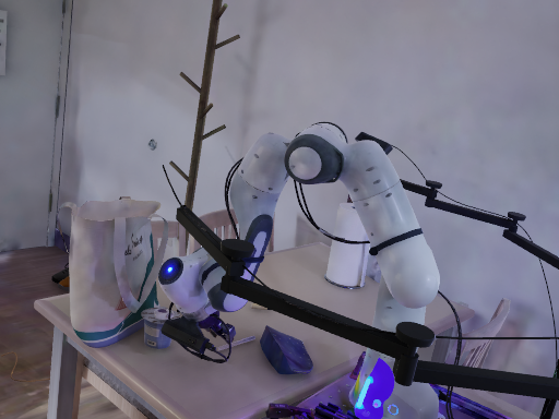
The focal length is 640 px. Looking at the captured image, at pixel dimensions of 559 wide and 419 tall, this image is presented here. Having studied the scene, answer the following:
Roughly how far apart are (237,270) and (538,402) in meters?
1.793

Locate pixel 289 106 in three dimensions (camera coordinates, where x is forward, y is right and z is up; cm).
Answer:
(286.0, 4.6, 46.1)

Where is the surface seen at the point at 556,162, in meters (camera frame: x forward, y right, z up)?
(2.138, 0.925, 0.159)

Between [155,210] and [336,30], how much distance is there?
123.3 centimetres

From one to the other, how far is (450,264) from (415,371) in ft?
5.613

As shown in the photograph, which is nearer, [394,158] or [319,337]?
[319,337]

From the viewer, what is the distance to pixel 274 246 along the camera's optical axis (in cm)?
300.6

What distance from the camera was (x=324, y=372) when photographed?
1.737 meters

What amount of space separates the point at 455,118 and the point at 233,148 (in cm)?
116.3

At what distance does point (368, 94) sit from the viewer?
2.588 m

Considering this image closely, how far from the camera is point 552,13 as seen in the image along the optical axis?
2098 millimetres

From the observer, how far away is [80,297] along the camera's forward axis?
1.647 metres

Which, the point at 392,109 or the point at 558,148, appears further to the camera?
the point at 392,109

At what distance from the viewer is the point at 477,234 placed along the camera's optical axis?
2.345 m

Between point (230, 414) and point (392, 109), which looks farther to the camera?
point (392, 109)

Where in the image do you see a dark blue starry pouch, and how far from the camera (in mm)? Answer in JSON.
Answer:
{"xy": [277, 351], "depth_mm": 1706}

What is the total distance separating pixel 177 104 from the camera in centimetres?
335.3

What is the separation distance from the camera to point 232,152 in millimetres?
3127
